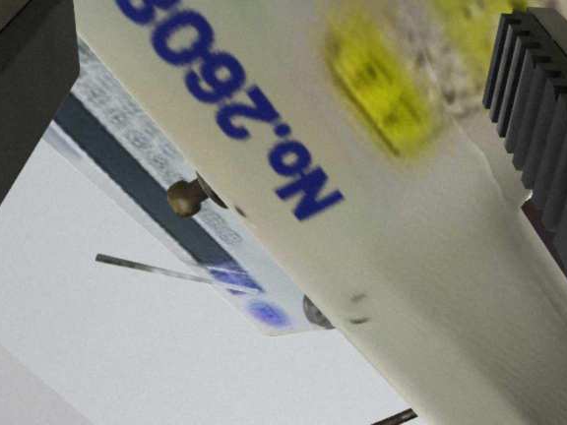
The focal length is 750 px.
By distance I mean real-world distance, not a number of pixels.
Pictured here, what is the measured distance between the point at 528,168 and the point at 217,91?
0.430 feet

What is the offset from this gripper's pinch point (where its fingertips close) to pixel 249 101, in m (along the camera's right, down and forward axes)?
(-0.010, -0.008, 0.106)

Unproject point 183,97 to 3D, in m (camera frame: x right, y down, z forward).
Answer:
(-0.027, -0.031, 0.202)

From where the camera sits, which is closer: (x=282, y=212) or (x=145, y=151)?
(x=282, y=212)

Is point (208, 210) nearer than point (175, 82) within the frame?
No

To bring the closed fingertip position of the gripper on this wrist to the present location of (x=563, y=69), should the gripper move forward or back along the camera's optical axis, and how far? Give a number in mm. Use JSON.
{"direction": "back", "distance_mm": 19}

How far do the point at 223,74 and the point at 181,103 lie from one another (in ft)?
0.051

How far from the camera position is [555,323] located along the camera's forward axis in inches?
10.65

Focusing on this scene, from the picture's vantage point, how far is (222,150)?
21.3 centimetres

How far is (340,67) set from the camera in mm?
197

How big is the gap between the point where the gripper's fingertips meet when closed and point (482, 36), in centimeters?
11.1

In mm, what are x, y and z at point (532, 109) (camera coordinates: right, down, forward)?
(26, -11, 79)

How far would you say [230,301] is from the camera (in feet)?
1.249

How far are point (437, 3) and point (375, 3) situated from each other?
1.6cm

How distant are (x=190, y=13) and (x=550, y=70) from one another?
12.6 cm

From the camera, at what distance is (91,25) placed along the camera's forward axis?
194 millimetres

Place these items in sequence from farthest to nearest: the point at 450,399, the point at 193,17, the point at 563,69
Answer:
the point at 450,399 → the point at 193,17 → the point at 563,69

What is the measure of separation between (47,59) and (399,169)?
14.6cm

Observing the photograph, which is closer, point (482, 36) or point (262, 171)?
point (482, 36)

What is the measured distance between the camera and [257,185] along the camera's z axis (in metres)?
0.220

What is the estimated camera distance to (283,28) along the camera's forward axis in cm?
19.0

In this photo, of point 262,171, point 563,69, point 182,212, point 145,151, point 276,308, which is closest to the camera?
point 563,69

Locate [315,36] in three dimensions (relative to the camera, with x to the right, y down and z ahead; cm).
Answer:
(0.8, -4.5, 19.2)

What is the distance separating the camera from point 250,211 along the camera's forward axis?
0.229m

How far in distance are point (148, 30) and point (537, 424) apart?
0.216 meters

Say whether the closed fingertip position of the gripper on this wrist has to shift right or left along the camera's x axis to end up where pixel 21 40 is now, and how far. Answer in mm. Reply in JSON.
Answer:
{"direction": "left", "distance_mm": 27}

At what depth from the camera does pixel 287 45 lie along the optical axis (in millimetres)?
193
